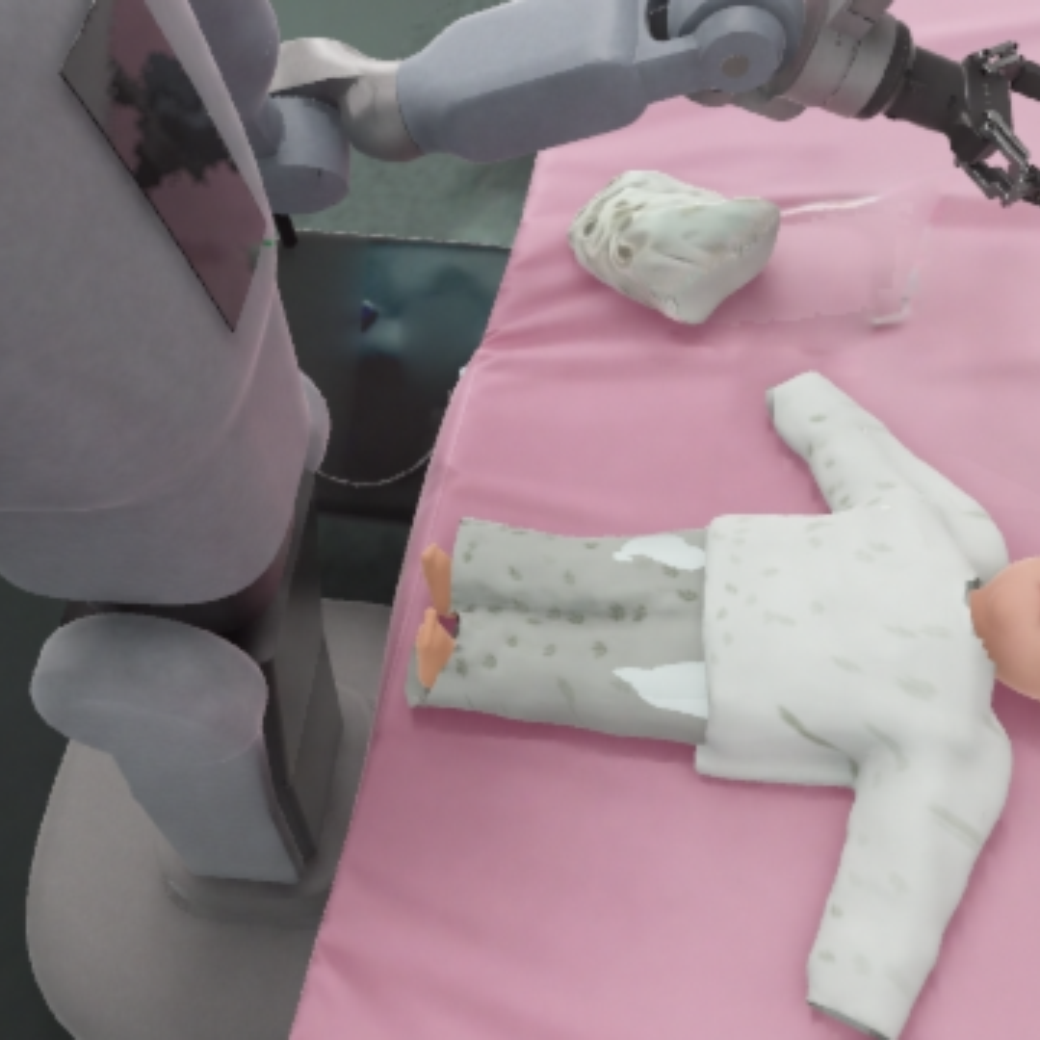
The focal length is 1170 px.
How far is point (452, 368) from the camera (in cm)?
143.2
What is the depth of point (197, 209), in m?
0.508
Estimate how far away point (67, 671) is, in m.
0.689
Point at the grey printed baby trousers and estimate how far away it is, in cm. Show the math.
Location: (541, 625)
Edges: (554, 723), (577, 537)
Size in pixels = sqrt((577 - 554)**2 + (723 - 537)**2) = 187 px
True size ~ 13.4 cm
Distance = focal length * true size / size in pixels = 1170 * 13.4 / 187 = 83.8 cm
